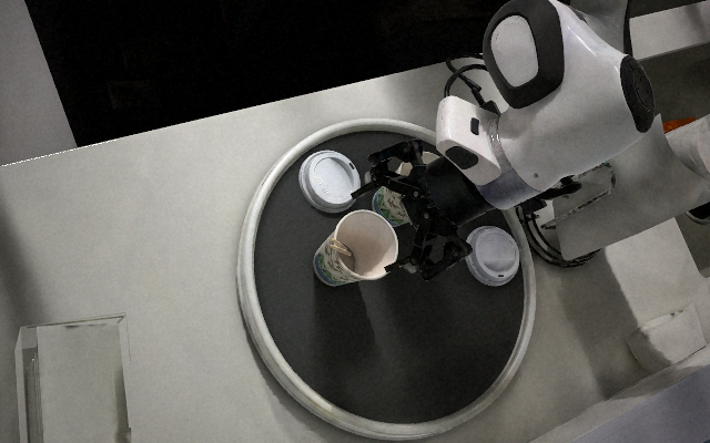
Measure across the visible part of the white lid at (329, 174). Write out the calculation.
Real size ≈ 8.7 cm
Endpoints: (329, 150), (329, 212)
Size in pixels = 212 - 150 = 62 px
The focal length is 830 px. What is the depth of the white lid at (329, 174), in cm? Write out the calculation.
Distance = focal length · real size / size in pixels = 830 · 8.7 / 62 = 116.5 cm
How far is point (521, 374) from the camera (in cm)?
123.0
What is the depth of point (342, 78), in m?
2.272
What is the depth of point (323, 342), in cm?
109.6
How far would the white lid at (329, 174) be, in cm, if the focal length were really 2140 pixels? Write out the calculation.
Distance = focal length · real size / size in pixels = 2140 · 8.7 / 62 = 300.3 cm
